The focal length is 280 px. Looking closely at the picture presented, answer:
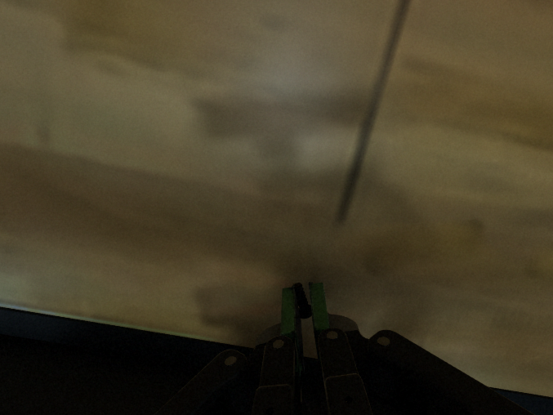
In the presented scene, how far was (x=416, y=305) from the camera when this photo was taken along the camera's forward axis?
16.8cm

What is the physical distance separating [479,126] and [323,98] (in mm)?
79

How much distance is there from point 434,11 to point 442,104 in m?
0.039

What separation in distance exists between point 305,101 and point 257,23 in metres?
0.039

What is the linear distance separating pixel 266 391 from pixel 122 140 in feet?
0.431

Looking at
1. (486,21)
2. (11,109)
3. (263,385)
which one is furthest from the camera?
(11,109)

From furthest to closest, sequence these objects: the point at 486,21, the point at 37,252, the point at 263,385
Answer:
the point at 37,252 > the point at 486,21 > the point at 263,385

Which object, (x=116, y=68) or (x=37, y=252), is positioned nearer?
(x=116, y=68)

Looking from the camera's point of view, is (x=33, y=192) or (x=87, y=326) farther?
(x=87, y=326)

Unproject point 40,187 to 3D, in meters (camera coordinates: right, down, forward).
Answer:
(-0.123, -0.010, 0.157)

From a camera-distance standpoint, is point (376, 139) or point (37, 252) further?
point (37, 252)

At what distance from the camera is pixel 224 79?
13.6 cm

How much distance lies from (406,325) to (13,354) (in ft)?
0.783

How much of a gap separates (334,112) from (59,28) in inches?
5.05

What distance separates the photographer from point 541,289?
0.526 feet

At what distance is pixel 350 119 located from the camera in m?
0.138

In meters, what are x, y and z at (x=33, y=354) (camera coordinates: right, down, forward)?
(-0.145, 0.089, 0.176)

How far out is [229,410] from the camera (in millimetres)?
108

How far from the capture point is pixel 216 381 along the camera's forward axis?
0.326 feet

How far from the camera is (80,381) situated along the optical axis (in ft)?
0.541

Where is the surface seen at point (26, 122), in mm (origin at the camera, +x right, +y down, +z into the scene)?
(-121, -41, 147)

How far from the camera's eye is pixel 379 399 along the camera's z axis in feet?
0.338

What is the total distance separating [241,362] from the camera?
105mm
